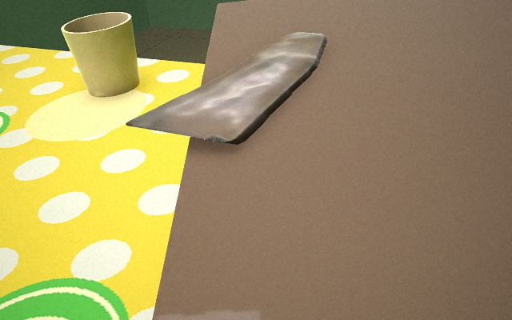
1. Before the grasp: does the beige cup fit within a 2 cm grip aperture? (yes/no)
No
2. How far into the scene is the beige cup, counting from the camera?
Approximately 34.8 cm
